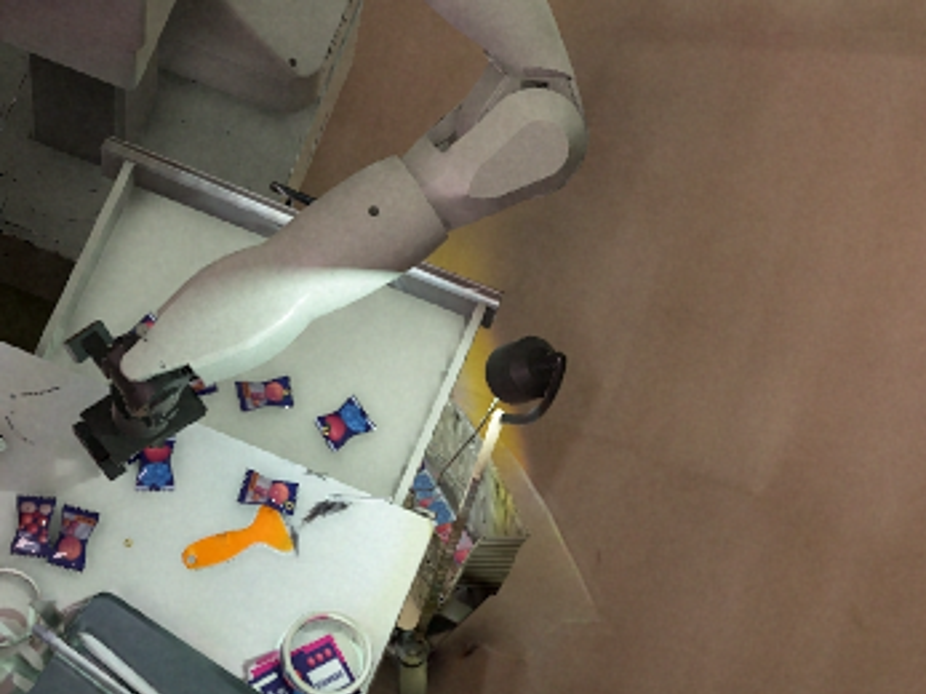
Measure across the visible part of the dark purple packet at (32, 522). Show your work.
True size ≈ 6.3 cm
Endpoints: (29, 557), (36, 496)
Apparent size = √((36 − 29)² + (557 − 496)²) = 61 px
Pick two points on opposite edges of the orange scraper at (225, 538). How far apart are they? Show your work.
True size ≈ 10.2 cm
Endpoints: (187, 546), (285, 526)
Apparent size = √((285 − 187)² + (546 − 526)²) = 100 px
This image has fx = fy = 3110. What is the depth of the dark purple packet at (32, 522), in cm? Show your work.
Depth = focal length × true size / apparent size = 3110 × 6.3 / 61 = 321.2 cm
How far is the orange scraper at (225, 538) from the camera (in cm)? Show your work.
Depth = focal length × true size / apparent size = 3110 × 10.2 / 100 = 317.2 cm
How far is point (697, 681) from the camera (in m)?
4.007
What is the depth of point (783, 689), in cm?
402.4
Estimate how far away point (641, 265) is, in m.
4.145
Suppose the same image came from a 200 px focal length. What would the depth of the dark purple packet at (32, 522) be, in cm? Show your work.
Depth = focal length × true size / apparent size = 200 × 6.3 / 61 = 20.7 cm
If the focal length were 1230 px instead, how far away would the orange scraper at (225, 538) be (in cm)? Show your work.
Depth = focal length × true size / apparent size = 1230 × 10.2 / 100 = 125.5 cm
